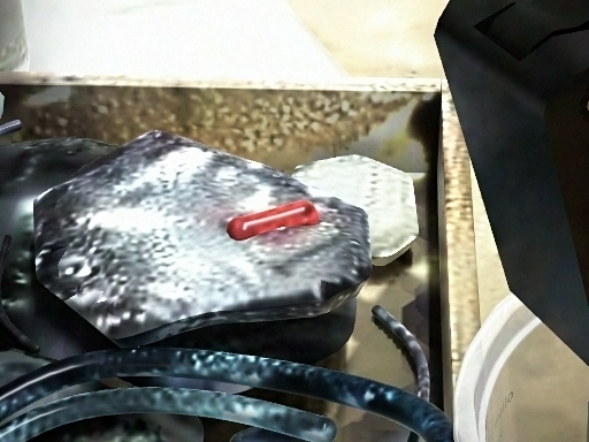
* **further back: the point at x=482, y=50 or the dark blue curved band located at x=330, y=385:** The dark blue curved band located at x=330, y=385
* **the thin dark curved strip located at x=9, y=328 range from camera:** 35.8 cm
* **range to the point at x=380, y=347:** 37.9 cm
